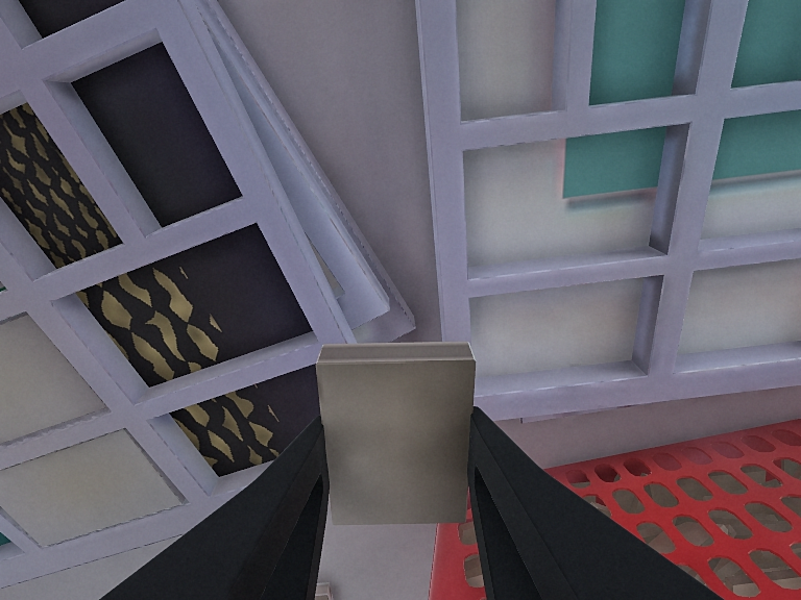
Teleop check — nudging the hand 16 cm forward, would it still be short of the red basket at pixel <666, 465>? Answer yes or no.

no

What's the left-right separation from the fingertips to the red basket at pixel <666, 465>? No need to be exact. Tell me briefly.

Should be 18 cm to the right.

